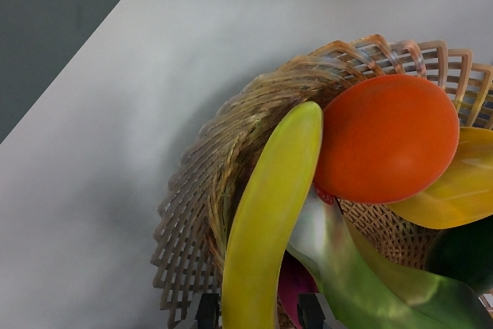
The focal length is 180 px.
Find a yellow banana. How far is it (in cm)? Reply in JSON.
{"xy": [261, 253], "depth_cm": 9.1}
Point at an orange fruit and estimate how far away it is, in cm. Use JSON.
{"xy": [404, 140], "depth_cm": 7.2}
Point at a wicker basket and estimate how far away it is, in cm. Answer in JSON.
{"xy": [249, 110], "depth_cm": 10.0}
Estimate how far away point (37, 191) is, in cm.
13.5
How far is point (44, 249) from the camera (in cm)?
14.4
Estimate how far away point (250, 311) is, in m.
0.094
